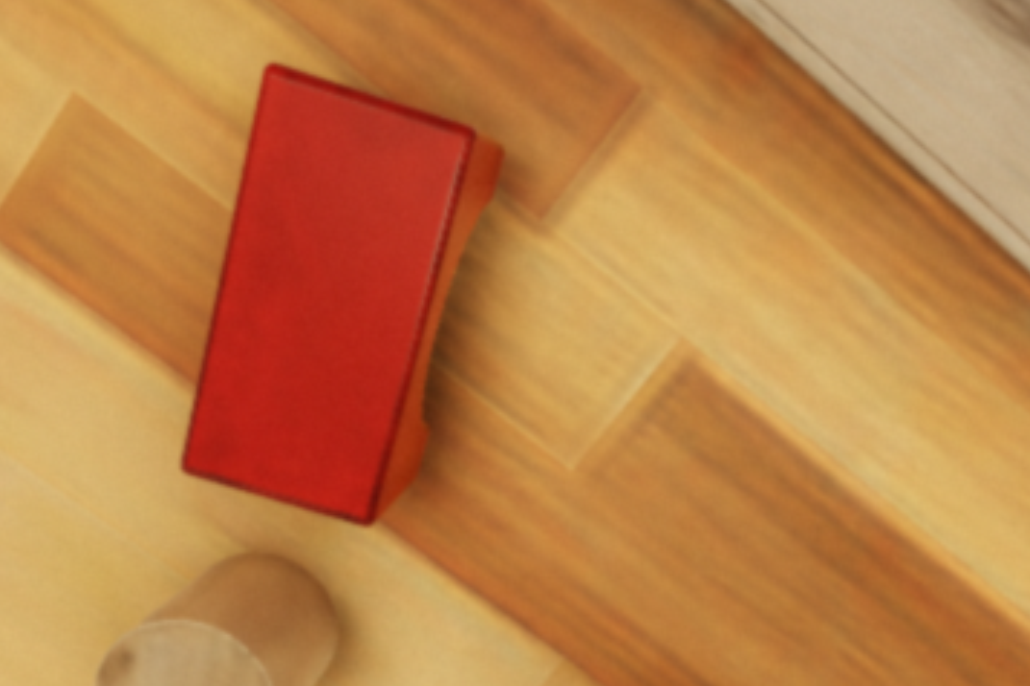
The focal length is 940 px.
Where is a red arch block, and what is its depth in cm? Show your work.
Location: (362, 255)
Endpoints: (278, 501), (388, 98)
Span in the image = √((388 - 278)² + (501 - 98)²) = 418 px
Physical span ≈ 6.0 cm
Depth = focal length × physical span / span in the image = 940 × 6.0 / 418 = 13.5 cm
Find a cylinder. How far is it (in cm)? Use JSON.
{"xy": [246, 641], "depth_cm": 14.5}
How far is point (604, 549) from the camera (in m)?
0.172
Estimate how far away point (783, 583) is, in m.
0.174
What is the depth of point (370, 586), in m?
0.174
